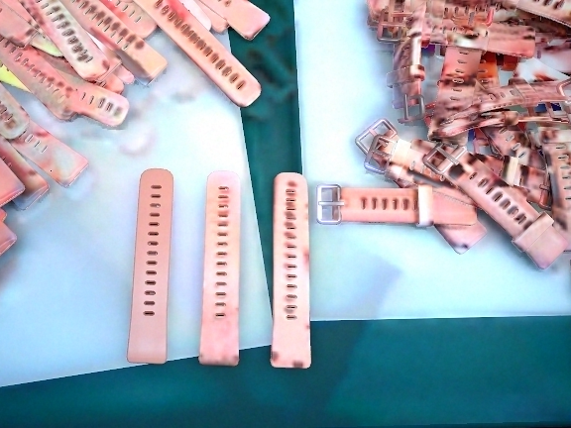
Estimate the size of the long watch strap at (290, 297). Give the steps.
Physical size: about 10.2 cm
Edge pixels: (290, 172), (290, 367)
Size in the image = 367 - 172 = 195 px
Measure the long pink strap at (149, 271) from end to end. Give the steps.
Physical size: about 10.2 cm
Edge pixels: (146, 363), (154, 168)
Size in the image = sqrt((154 - 146)^2 + (363 - 168)^2) = 195 px
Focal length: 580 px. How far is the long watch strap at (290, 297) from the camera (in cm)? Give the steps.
Distance from the camera = focal length * physical size / size in the image = 580 * 10.2 / 195 = 30.3 cm
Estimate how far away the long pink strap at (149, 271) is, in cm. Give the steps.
Distance from the camera = focal length * physical size / size in the image = 580 * 10.2 / 195 = 30.3 cm
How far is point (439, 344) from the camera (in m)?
0.30
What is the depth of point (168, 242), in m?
0.30
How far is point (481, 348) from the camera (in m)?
0.30
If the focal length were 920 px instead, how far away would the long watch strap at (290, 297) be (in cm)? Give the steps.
Distance from the camera = focal length * physical size / size in the image = 920 * 10.2 / 195 = 48.1 cm
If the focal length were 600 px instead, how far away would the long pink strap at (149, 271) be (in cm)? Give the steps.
Distance from the camera = focal length * physical size / size in the image = 600 * 10.2 / 195 = 31.4 cm
